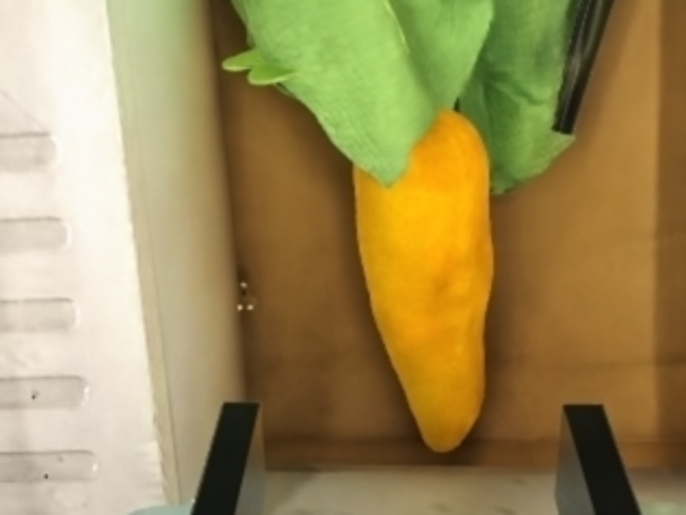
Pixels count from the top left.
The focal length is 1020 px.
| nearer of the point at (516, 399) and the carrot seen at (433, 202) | the carrot seen at (433, 202) |
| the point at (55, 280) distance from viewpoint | 234 mm |
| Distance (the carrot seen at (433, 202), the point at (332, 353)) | 84 mm |
